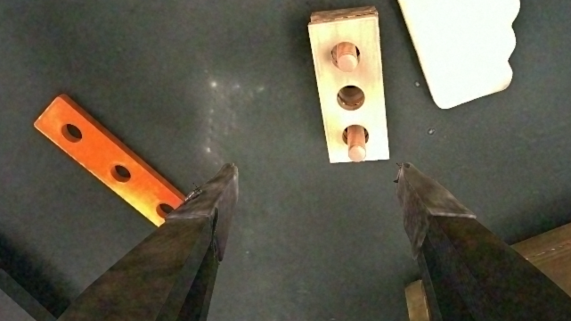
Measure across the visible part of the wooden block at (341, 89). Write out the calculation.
Physical size ≈ 2.8 cm
Opposite edges: (319, 92), (382, 86)
Size in pixels = √((382 − 319)² + (92 − 86)²) = 63 px
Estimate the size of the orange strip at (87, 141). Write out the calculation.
Physical size ≈ 8.4 cm
Opposite edges: (47, 107), (159, 204)
Size in pixels = √((159 − 47)² + (204 − 107)²) = 148 px
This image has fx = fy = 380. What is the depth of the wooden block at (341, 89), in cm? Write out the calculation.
Distance from the camera = focal length × physical size / size in pixels = 380 × 2.8 / 63 = 16.9 cm
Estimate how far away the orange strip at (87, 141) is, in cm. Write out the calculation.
Distance from the camera = focal length × physical size / size in pixels = 380 × 8.4 / 148 = 21.6 cm
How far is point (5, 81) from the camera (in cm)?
21.7
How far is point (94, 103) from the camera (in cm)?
21.7
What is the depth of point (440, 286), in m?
0.11
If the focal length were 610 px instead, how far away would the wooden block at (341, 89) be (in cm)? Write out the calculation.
Distance from the camera = focal length × physical size / size in pixels = 610 × 2.8 / 63 = 27.1 cm
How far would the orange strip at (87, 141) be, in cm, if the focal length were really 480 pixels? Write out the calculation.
Distance from the camera = focal length × physical size / size in pixels = 480 × 8.4 / 148 = 27.2 cm
